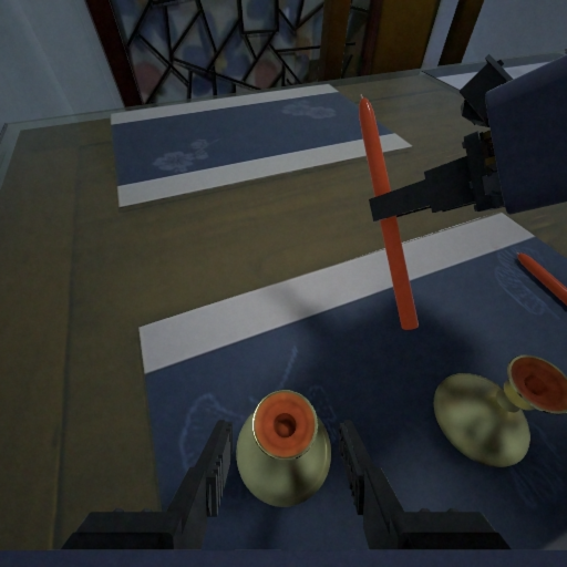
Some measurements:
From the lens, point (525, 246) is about 34.7 centimeters away.
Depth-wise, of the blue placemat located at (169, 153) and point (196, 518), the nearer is point (196, 518).
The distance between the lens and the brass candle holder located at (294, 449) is 15.3 centimeters.
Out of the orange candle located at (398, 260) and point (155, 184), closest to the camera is the orange candle located at (398, 260).
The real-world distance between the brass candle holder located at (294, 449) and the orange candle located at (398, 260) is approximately 13.6 centimeters.
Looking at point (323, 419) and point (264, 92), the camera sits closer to point (323, 419).
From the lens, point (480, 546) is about 7.3 centimeters away.
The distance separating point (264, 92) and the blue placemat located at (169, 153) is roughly 28.9 centimeters.
